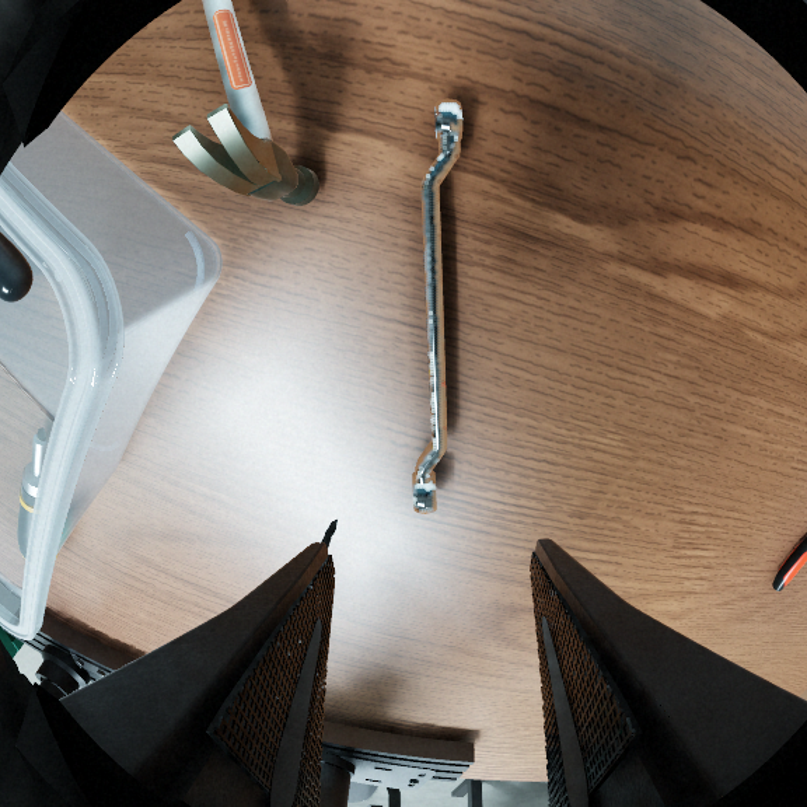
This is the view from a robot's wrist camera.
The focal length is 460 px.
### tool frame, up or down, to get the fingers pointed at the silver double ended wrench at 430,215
Move up.

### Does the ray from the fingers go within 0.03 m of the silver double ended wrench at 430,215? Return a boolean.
False

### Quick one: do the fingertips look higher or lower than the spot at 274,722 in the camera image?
In the camera image, the fingertips appear higher than the spot at 274,722.

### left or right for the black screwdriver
The black screwdriver? left.

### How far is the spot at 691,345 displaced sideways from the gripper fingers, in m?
I'd say 0.112 m to the right.

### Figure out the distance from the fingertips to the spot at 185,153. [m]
0.118 m, roughly.

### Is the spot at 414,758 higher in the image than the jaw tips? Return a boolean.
False.

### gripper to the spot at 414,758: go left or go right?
Looks like left.

